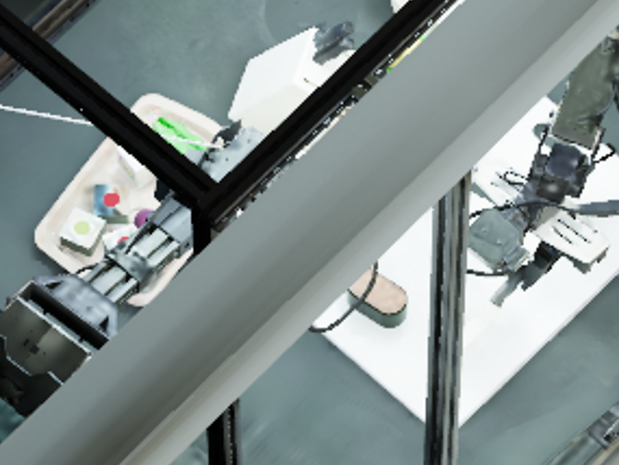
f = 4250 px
The distance from the camera to the spot at <604, 446> comes out to 431 cm.
The picture puts the spot at <455, 400> at a depth of 337 cm.
The spot at <200, 183> and the spot at <598, 253> differ in depth, and the closer of them is the spot at <200, 183>.
Measured from the camera, the spot at <450, 322> is 323 cm away.
The camera is separated from the spot at <591, 101> by 414 cm.
